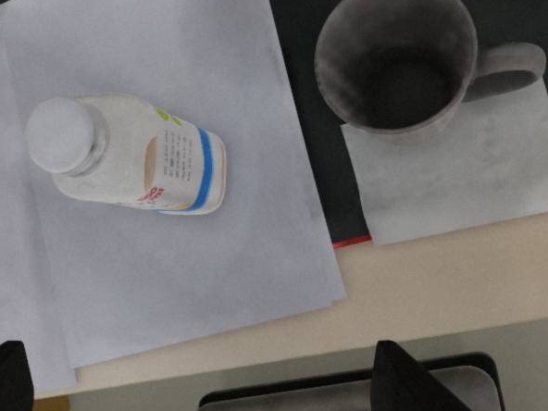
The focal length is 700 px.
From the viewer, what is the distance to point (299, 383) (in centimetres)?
112.6

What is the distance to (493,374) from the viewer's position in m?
1.05

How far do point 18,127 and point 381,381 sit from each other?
49.5cm

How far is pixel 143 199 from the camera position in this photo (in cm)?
39.4

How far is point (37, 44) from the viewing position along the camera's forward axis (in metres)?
0.55

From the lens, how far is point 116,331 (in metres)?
0.52

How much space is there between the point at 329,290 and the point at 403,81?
147mm

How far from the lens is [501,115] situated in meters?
0.46

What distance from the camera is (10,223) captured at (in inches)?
21.72

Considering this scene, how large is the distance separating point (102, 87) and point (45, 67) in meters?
0.05

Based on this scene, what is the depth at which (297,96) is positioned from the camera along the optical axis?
0.50 metres

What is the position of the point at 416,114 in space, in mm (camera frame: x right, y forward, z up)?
(92, 472, 59)

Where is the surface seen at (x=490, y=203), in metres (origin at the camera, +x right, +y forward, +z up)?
(0.138, 0.459, 0.001)

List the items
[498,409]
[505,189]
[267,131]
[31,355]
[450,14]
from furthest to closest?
[498,409]
[31,355]
[267,131]
[505,189]
[450,14]

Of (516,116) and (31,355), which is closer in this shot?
(516,116)

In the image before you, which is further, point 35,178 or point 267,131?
point 35,178

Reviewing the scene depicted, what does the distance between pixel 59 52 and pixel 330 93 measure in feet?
0.83

